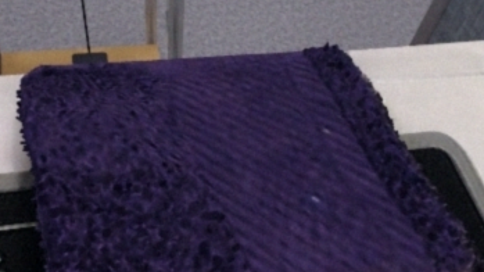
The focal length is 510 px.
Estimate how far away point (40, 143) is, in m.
0.136
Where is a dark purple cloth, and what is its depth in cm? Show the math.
Location: (250, 224)
Endpoints: (41, 238), (407, 151)
Size in the image = √((407 - 41)² + (238 - 151)²) = 376 px
True size ≈ 10.3 cm
Depth = focal length × true size / size in the image = 510 × 10.3 / 376 = 14.0 cm
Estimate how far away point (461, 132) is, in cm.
18.5
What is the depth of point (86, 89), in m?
0.154
